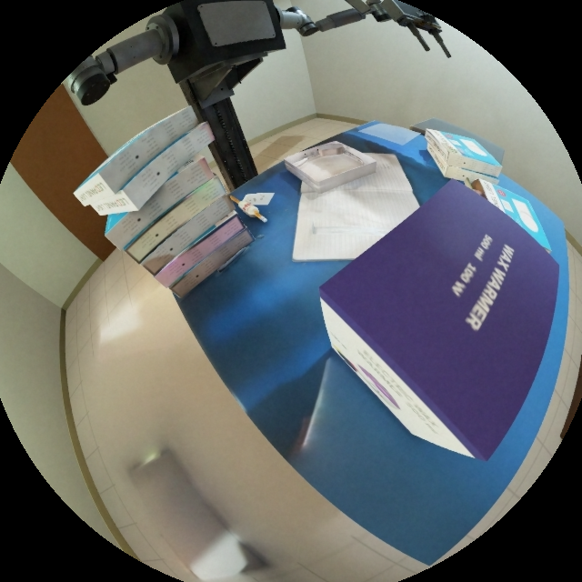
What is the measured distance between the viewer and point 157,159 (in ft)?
0.652

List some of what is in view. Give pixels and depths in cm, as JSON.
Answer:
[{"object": "purple printed carton", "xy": [444, 306], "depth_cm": 10.6}, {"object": "box", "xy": [165, 231], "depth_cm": 26.7}, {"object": "translucent plastic sheet", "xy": [389, 135], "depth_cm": 49.9}, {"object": "open lined notebook", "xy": [388, 193], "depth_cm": 38.2}]

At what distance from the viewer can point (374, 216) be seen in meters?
0.356

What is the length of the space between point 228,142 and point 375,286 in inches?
33.40

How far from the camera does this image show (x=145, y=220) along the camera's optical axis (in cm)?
23.9

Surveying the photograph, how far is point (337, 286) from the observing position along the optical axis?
12.8 centimetres

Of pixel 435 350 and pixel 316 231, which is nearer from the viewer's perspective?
pixel 435 350

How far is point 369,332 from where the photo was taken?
4.33 inches

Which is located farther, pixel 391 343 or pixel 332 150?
pixel 332 150

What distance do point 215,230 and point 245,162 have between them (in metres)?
0.686

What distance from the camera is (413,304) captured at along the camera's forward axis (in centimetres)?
11.2

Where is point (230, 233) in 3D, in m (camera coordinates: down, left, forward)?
(-0.098, 0.102, 0.342)

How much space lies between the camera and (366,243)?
33.0cm

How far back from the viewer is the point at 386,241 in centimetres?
13.7

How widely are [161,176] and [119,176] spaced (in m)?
0.059

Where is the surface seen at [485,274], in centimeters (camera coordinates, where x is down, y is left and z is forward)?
(-1.2, -13.8, 10.7)

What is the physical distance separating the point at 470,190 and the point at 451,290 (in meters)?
0.139

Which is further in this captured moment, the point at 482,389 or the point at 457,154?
the point at 457,154
